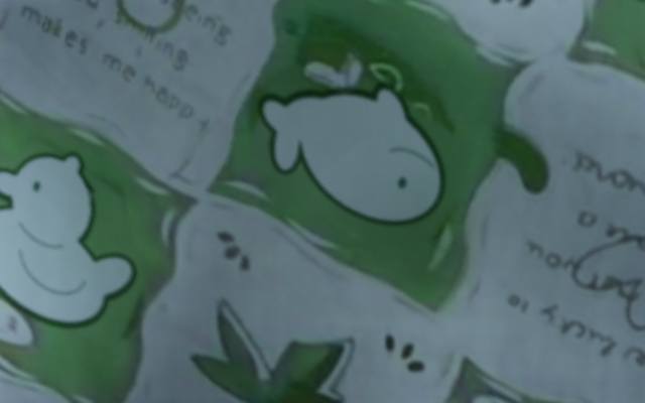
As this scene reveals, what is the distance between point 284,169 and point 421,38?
33mm

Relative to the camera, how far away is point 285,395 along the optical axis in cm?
10.6

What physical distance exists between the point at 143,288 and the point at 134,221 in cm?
1.2

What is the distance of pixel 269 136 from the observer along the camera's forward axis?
0.106 metres

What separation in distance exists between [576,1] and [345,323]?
0.068 meters

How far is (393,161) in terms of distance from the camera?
0.104 meters

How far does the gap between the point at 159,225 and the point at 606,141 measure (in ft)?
0.259

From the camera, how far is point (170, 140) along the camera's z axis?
10.7cm

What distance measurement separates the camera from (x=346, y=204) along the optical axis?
105 mm

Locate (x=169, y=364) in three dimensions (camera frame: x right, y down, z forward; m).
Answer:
(-0.027, 0.029, 0.108)

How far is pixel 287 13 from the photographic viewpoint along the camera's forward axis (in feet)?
0.346

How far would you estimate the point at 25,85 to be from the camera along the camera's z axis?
10.9cm

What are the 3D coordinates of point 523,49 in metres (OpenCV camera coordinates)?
(0.034, -0.026, 0.103)

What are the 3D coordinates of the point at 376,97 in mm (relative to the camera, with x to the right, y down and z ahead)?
(9, -18, 104)

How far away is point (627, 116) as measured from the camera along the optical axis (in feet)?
0.333

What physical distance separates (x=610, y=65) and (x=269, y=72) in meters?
0.058

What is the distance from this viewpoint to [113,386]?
10.9 centimetres
